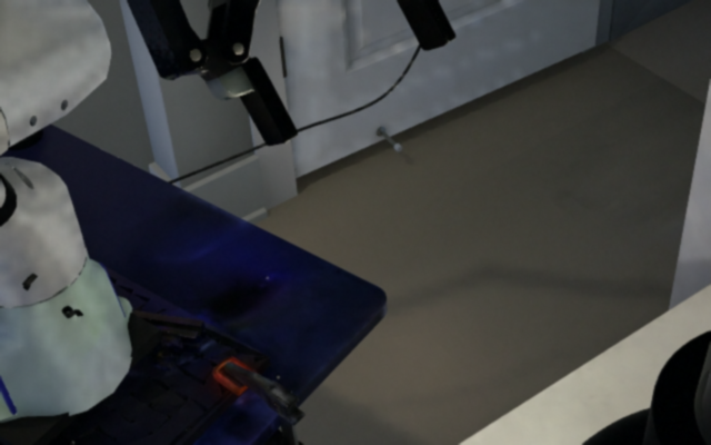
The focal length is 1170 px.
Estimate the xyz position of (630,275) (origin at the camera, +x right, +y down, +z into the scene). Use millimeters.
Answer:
(541, 104, 2308)

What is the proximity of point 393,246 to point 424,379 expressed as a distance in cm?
35.8

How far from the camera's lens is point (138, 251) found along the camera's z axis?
1.341m

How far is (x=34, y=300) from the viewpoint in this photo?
103.0cm

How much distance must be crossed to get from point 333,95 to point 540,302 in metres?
0.604

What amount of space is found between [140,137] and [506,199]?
0.773 metres

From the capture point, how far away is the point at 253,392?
1.158 m

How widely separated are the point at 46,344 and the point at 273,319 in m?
0.268

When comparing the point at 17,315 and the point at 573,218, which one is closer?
the point at 17,315

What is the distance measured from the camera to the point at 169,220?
1.377 m

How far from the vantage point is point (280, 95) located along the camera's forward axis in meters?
2.342

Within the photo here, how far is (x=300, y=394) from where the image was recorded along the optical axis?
1179 millimetres

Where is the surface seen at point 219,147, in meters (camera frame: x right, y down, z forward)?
(-0.271, -0.149, 2.331)

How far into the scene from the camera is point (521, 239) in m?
2.398

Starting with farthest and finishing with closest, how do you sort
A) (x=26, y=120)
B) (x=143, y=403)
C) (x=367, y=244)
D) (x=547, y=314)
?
(x=367, y=244)
(x=547, y=314)
(x=143, y=403)
(x=26, y=120)

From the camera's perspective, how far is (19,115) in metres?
0.917

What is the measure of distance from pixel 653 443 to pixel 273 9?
2.142 metres

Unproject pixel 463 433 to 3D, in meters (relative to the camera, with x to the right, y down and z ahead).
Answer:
(0.189, 0.368, 2.048)

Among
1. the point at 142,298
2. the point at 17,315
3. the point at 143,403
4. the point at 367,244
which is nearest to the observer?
the point at 17,315

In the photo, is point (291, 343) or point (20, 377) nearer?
point (20, 377)

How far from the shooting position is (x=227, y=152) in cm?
235.2

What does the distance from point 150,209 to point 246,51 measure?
0.931 metres

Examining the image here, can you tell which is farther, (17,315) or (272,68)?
(272,68)
